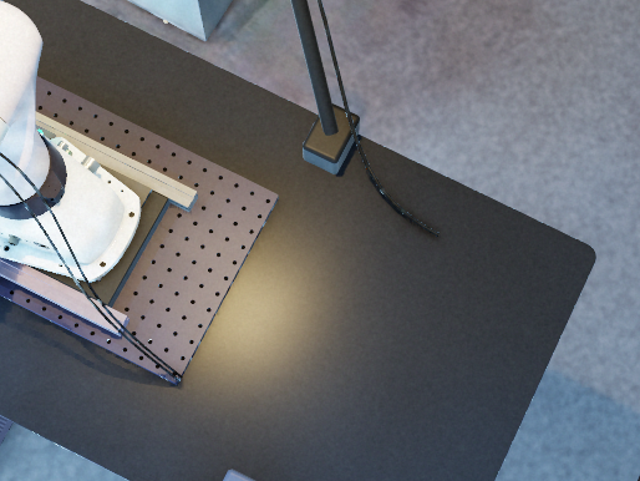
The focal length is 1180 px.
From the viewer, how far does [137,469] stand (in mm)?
1600

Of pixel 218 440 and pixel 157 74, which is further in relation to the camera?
pixel 157 74

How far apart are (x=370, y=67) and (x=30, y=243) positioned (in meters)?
1.439

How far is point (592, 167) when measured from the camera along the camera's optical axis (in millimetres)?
2824

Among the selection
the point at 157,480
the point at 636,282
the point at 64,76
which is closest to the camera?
the point at 157,480

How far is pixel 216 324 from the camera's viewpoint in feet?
5.424

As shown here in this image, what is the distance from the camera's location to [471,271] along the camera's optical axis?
167.6 centimetres

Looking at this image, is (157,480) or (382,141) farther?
(382,141)

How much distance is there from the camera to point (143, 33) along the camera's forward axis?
176.8 centimetres

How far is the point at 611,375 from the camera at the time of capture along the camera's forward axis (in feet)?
8.822

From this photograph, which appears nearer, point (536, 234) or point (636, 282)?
point (536, 234)

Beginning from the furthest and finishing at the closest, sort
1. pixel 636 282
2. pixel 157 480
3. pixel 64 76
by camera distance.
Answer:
1. pixel 636 282
2. pixel 64 76
3. pixel 157 480

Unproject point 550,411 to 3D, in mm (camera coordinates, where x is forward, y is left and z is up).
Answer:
(2666, -529, -392)

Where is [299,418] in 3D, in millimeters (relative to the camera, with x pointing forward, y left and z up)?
(1620, 28, -245)

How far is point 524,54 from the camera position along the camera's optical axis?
2900mm

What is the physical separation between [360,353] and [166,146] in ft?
1.339

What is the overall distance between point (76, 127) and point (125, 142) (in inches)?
2.89

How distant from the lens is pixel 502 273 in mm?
1676

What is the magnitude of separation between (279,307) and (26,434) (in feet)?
3.944

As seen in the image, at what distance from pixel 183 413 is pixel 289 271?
9.75 inches

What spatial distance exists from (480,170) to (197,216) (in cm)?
127.5

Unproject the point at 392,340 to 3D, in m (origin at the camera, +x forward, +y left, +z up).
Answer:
(1.649, -0.102, -0.141)

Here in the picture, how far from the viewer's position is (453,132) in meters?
2.845
